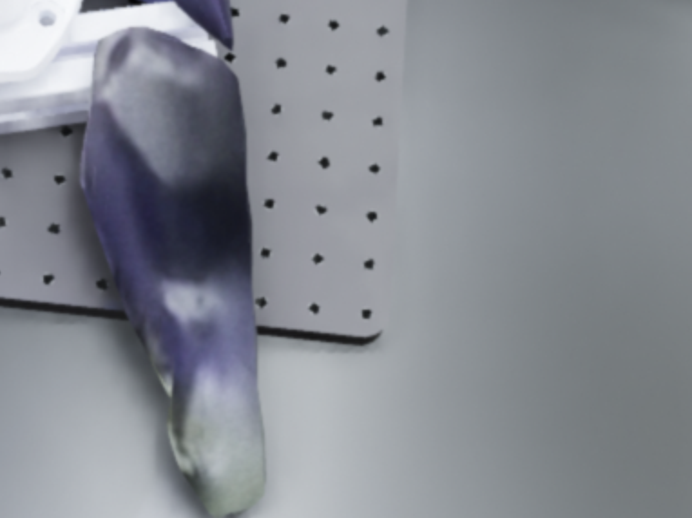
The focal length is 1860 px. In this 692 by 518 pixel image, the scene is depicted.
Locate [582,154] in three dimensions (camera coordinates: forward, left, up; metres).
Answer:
(0.962, -0.121, 0.053)

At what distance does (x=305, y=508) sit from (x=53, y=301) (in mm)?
153

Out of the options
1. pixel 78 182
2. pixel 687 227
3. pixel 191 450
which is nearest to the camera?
pixel 191 450

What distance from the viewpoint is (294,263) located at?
35.44 inches

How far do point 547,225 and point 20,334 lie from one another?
0.269 meters

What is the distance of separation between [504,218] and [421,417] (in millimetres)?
115

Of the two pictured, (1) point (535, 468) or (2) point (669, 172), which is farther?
(2) point (669, 172)

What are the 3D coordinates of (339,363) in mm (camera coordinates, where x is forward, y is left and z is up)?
(901, 3, -50)

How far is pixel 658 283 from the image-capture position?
0.944 m

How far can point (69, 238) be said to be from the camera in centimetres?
88.6

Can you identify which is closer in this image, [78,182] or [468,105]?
[78,182]

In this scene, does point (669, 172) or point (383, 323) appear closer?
point (383, 323)

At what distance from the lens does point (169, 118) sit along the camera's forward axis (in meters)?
0.855

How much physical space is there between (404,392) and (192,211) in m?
0.140

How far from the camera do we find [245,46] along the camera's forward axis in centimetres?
93.6

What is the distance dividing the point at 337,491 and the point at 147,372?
0.350ft

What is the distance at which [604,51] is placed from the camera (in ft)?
3.231

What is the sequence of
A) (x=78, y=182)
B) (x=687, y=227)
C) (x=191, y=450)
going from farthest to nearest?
(x=687, y=227), (x=78, y=182), (x=191, y=450)

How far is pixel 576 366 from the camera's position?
921 millimetres

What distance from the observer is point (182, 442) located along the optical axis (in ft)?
2.749

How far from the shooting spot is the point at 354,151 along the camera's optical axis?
926mm

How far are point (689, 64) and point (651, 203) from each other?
8.5 cm

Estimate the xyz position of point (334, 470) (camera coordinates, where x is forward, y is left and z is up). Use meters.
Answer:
(0.882, 0.006, -0.100)
